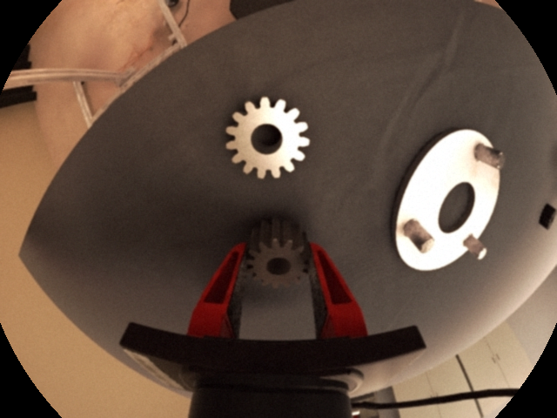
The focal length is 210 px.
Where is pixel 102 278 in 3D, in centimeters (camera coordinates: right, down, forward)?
(-22.5, 8.9, 18.7)

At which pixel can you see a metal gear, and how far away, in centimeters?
(271, 246), 11.9 centimeters

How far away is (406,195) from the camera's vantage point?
128mm

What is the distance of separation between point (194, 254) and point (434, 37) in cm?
25.7

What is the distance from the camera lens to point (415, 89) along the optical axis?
10.2cm

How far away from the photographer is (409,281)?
0.182 metres

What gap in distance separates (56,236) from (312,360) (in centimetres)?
32.9

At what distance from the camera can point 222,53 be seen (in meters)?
0.096

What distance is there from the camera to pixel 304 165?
129mm

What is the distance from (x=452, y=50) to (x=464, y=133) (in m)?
0.066

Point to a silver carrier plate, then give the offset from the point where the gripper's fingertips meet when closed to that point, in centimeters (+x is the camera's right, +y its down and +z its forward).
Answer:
(439, 171), offset (12.0, -5.1, -1.6)

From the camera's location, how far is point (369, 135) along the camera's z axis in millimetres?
119

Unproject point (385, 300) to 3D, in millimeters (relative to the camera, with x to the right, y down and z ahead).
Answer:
(119, 102, 194)

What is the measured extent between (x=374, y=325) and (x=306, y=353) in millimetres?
229

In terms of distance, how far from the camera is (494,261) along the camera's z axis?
0.183 meters

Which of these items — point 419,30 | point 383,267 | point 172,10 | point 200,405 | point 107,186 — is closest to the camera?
point 200,405

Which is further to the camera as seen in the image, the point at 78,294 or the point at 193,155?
the point at 78,294

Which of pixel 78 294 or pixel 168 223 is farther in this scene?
pixel 78 294

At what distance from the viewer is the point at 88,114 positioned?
76.7cm
